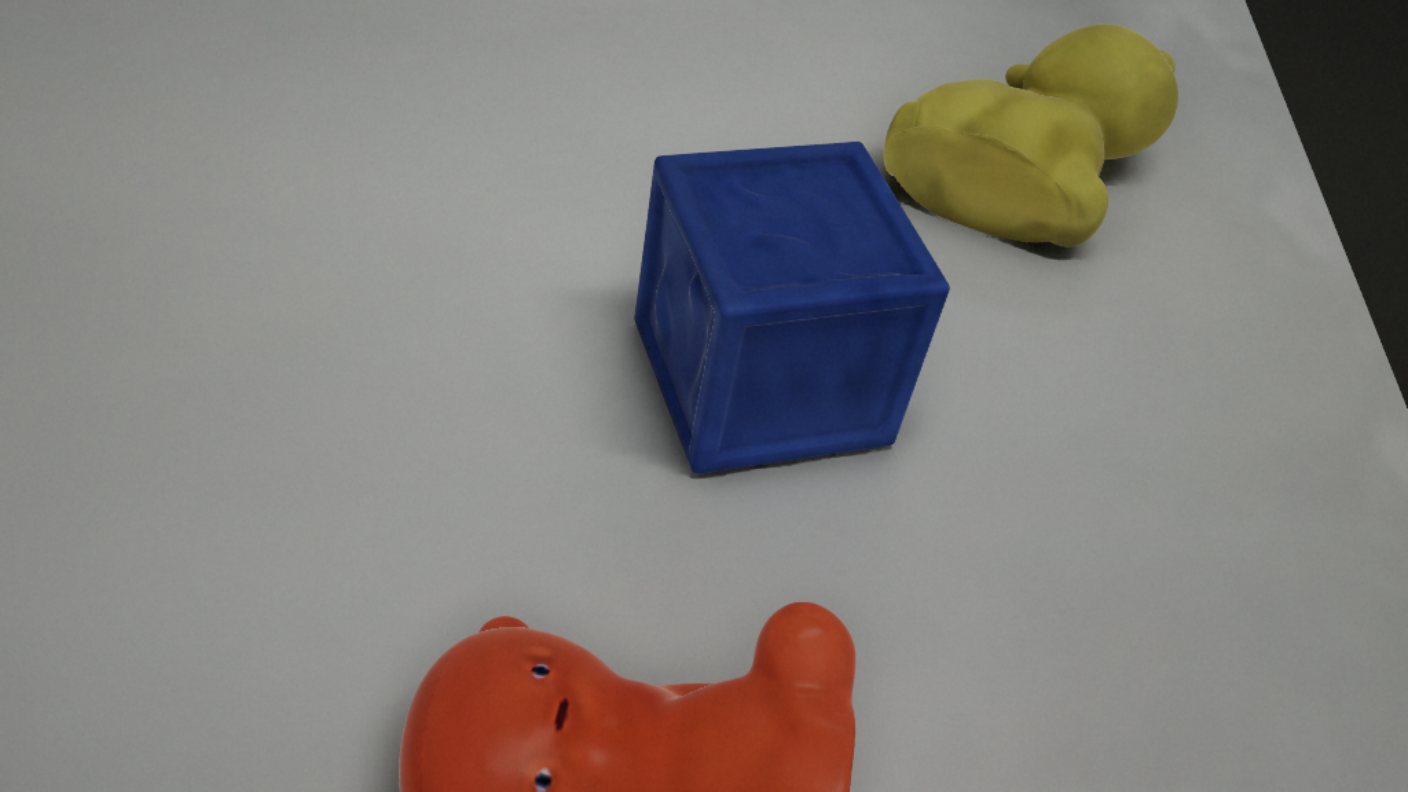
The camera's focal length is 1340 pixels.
Give me the range from the camera to the blue block at (776, 345). Around 29 centimetres.
Test: the yellow toy at (1108, 98) width greater than 10 centimetres? Answer yes or no. No.
What's the z-distance of the yellow toy at (1108, 98) from the camera? Around 40 centimetres.
